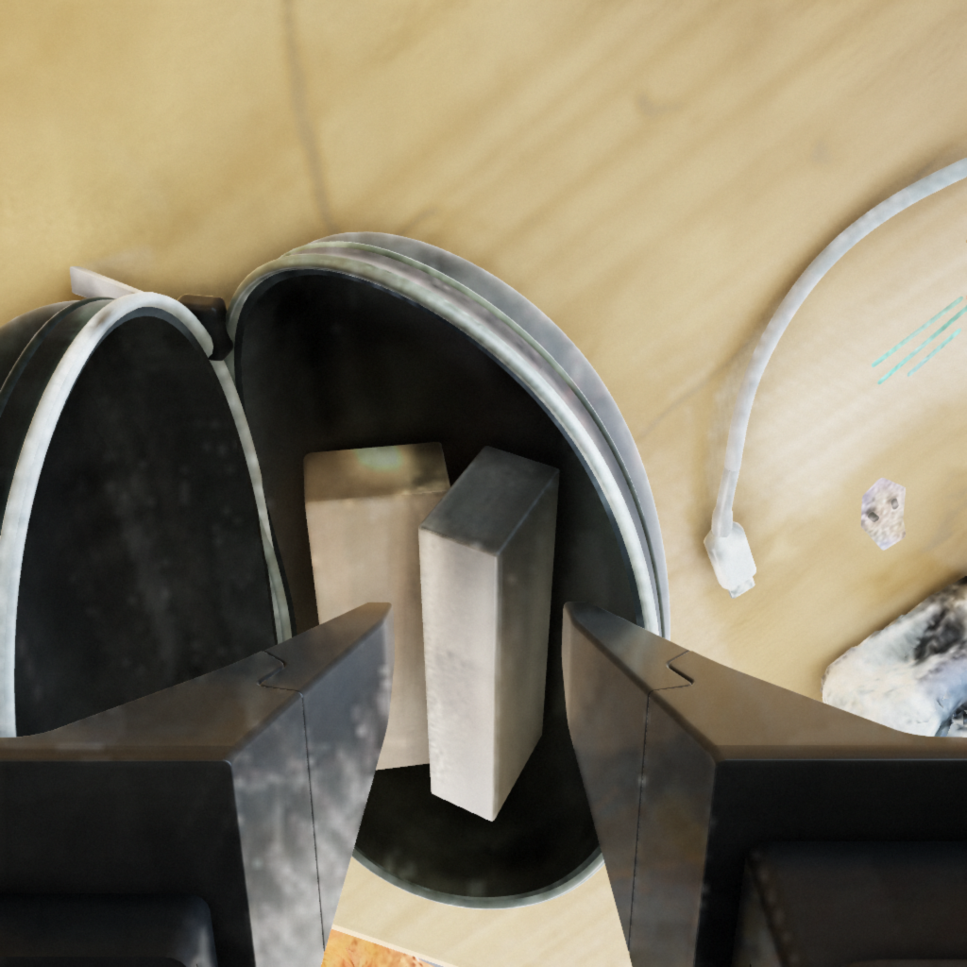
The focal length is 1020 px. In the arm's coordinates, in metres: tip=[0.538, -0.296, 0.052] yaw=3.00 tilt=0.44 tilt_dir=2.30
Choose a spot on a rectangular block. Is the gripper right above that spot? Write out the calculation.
Rectangular block: at (510, 546)
Where the gripper would land: (463, 590)
Offset right in the picture: about 0.007 m
Offset up in the picture: about 0.008 m
Picture right, in the arm's axes = (cos(yaw), sin(yaw)) = (cos(3.00), sin(3.00)) = (-0.990, 0.141)
Picture up, in the arm's axes = (-sin(yaw), cos(yaw)) = (-0.141, -0.990)
Move = offset right * picture right + offset up * picture up = 0.007 * (-0.990, 0.141) + 0.008 * (-0.141, -0.990) = (-0.008, -0.007) m
New position = tip + move = (0.538, -0.296) + (-0.008, -0.007) = (0.530, -0.303) m
Distance to move = sqrt((-0.008)^2 + (-0.007)^2) = 0.011 m
Lined up (within 0.02 m)? 0.011 < 0.02, so yes
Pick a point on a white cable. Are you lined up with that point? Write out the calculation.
White cable: at (730, 552)
Where the gripper would land: (463, 590)
Offset right in the picture: about 0.075 m
Offset up in the picture: about -0.043 m (measured in the arm's xy plane; from this camera angle, the point appears above the landing spot)
Picture right, in the arm's axes = (cos(yaw), sin(yaw)) = (cos(3.00), sin(3.00)) = (-0.990, 0.141)
Picture up, in the arm's axes = (-sin(yaw), cos(yaw)) = (-0.141, -0.990)
Move = offset right * picture right + offset up * picture up = 0.075 * (-0.990, 0.141) + (-0.043) * (-0.141, -0.990) = (-0.068, 0.053) m
New position = tip + move = (0.538, -0.296) + (-0.068, 0.053) = (0.470, -0.243) m
Distance to move = sqrt((-0.068)^2 + 0.053^2) = 0.086 m
Lined up (within 0.02 m)? 0.086 >= 0.02, so no
